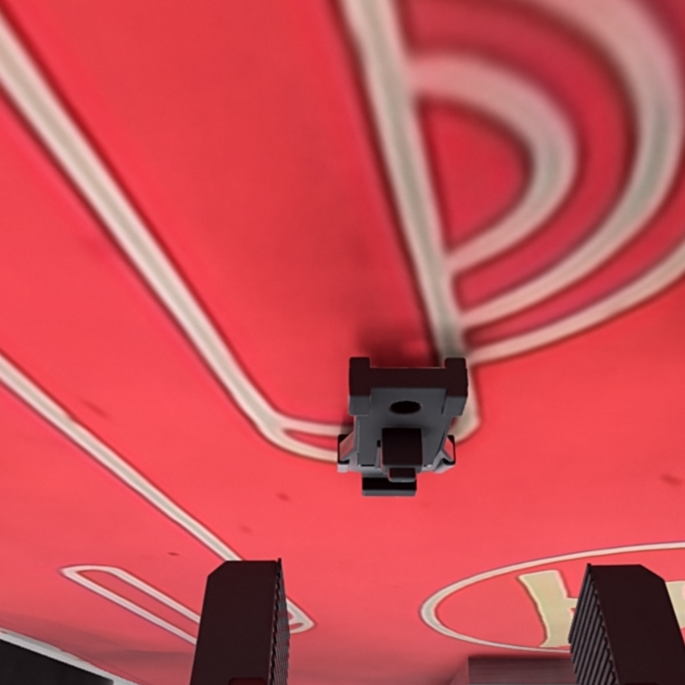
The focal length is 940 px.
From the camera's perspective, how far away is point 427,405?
0.13 metres

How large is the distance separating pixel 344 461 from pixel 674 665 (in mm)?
62

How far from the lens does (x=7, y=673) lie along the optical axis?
0.48m

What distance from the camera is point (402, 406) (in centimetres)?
13.3

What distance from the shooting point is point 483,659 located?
0.35 meters

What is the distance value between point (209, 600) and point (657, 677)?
5.0 cm

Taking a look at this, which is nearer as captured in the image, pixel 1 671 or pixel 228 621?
pixel 228 621

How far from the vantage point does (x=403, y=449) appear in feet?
0.45

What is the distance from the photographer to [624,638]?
10.2cm

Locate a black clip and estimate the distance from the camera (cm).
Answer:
(400,419), 13.4 cm

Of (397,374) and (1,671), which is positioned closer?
(397,374)

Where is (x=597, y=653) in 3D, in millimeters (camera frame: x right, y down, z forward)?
(29, 36, 107)

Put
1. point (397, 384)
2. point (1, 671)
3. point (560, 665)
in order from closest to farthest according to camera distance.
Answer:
point (397, 384)
point (560, 665)
point (1, 671)

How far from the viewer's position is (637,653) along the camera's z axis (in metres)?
0.10

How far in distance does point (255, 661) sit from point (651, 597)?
45 mm

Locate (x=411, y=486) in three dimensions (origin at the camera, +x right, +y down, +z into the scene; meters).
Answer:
(0.013, 0.026, 0.169)

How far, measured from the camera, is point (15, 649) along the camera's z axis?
19.08 inches
